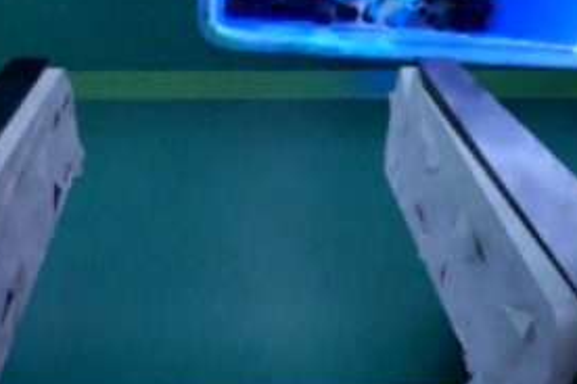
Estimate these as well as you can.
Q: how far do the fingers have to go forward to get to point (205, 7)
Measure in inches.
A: 16.4 inches forward.
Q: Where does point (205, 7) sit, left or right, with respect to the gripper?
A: Easy: left.
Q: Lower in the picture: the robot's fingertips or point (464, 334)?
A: In the picture, point (464, 334) appears lower than the robot's fingertips.
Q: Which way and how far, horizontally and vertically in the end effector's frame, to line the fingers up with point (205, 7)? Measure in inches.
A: It's 0.9 inches left and 4.7 inches down in the gripper's frame.
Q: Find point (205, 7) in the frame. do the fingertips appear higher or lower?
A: In the frame, the fingertips appear lower than point (205, 7).
